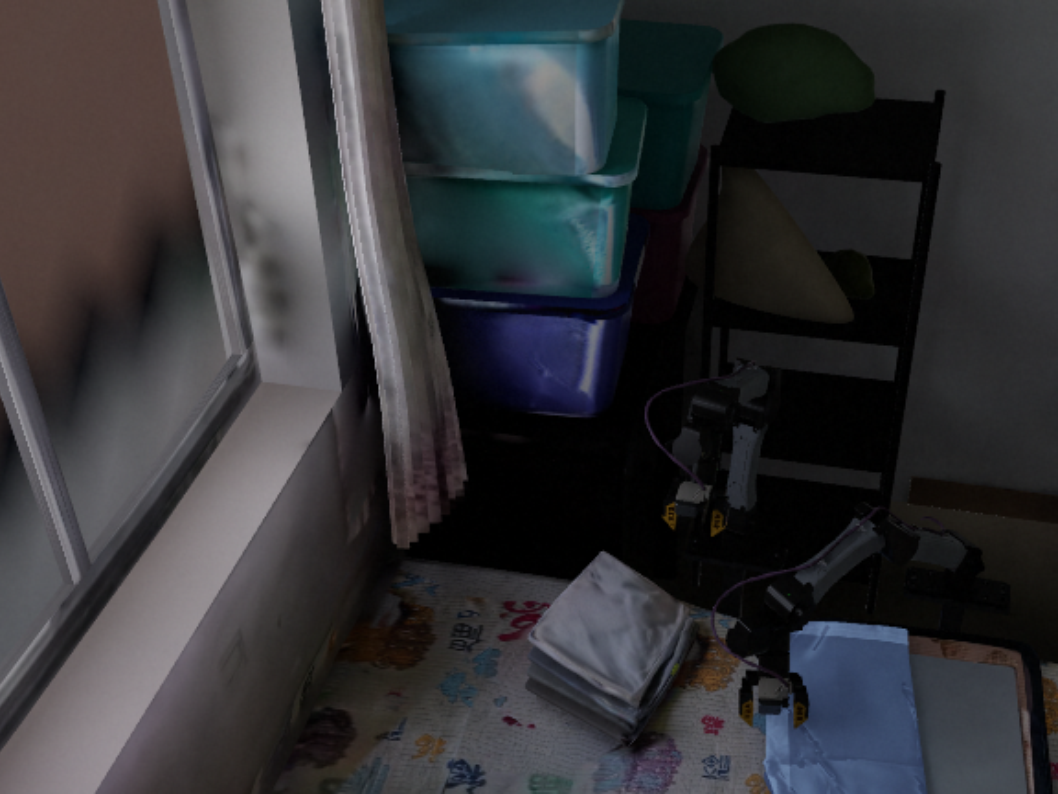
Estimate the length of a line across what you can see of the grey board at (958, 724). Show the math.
Real span ≈ 19.4 cm
Edges: (918, 729), (1018, 718)
Apparent span = √((1018 - 918)² + (729 - 718)²) = 101 px
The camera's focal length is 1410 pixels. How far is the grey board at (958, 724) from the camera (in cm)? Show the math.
Distance from the camera = focal length × real span / apparent span = 1410 × 19.4 / 101 = 270.8 cm
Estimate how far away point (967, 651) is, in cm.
281.1
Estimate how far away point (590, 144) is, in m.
2.527
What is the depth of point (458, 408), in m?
2.989
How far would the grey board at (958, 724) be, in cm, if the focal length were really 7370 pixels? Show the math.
Distance from the camera = focal length × real span / apparent span = 7370 × 19.4 / 101 = 1415.6 cm
